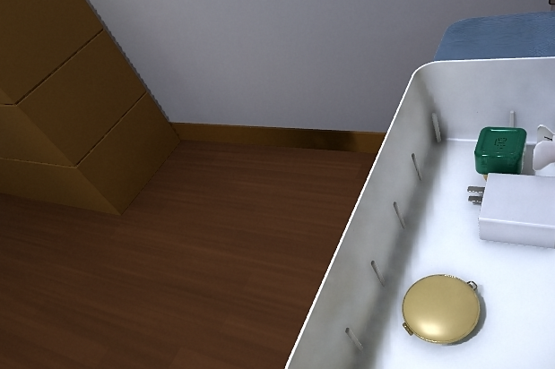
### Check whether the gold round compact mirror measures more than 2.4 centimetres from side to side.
yes

